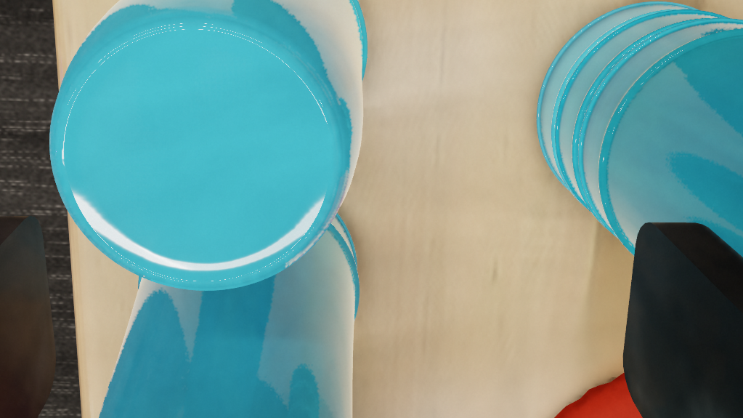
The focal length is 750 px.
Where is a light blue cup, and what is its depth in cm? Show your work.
Position in the image: (267, 130)
Edge pixels: (85, 38), (354, 172)
Size in the image = √((354 − 85)² + (172 − 38)²) = 301 px
Actual size ≈ 5.1 cm
Depth = focal length × actual size ÷ size in the image = 750 × 5.1 ÷ 301 = 12.7 cm
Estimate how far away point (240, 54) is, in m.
0.124
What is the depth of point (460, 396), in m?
0.278
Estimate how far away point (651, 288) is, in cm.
7.9
